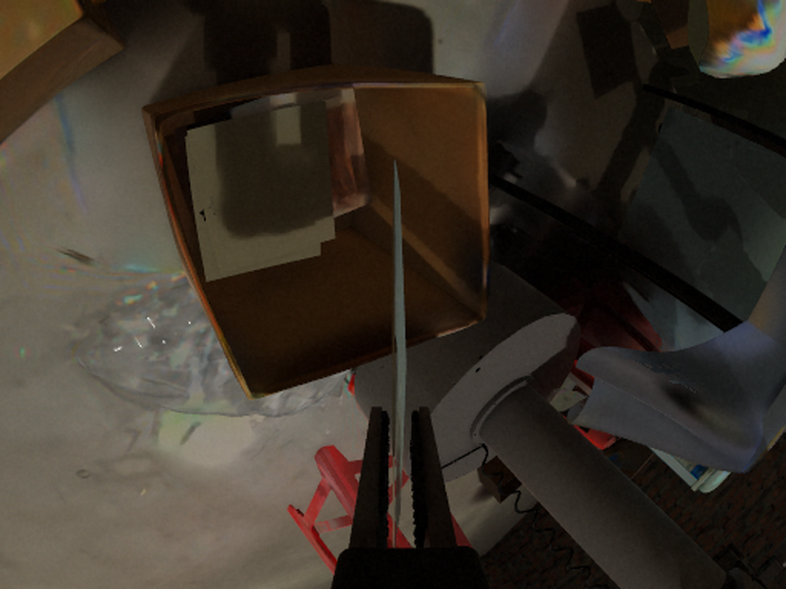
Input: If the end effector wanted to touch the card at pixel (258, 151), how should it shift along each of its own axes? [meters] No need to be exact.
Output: left 0.16 m, up 0.11 m, forward 0.35 m
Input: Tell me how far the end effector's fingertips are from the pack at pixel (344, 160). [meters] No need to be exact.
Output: 0.44 m
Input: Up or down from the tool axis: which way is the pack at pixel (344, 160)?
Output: up
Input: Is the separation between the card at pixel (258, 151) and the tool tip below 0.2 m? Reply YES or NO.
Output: NO
